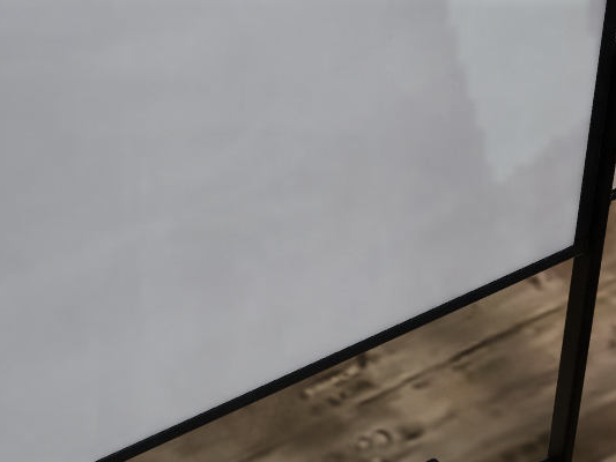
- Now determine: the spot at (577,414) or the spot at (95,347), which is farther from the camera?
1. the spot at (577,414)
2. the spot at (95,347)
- 1
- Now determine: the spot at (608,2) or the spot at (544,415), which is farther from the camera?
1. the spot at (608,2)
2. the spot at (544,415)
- 2
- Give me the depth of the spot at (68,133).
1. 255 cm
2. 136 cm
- 1
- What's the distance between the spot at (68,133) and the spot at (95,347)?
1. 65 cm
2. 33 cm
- 2
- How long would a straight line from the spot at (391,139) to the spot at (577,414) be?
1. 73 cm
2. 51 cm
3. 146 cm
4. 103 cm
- 1
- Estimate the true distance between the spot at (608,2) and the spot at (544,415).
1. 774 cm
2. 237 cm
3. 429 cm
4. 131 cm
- 4
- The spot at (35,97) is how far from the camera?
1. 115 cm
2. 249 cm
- 2
